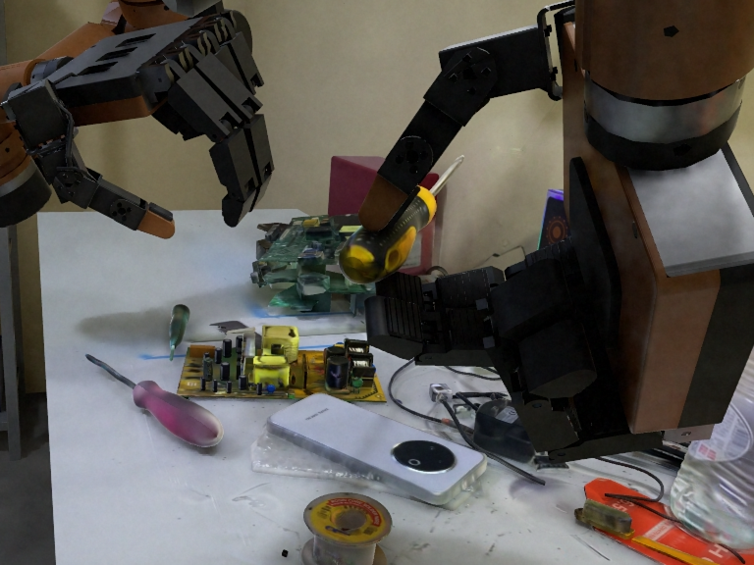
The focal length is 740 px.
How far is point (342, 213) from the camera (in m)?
1.26
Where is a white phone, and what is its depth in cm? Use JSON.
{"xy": [333, 422], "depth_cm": 63.2}
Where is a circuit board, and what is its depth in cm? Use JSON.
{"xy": [279, 355], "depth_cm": 74.4}
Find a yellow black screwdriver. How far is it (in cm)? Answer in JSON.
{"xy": [389, 248], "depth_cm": 37.5}
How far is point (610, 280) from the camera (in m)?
0.27
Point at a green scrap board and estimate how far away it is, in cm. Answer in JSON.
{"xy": [287, 296], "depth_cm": 96.2}
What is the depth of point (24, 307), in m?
2.33
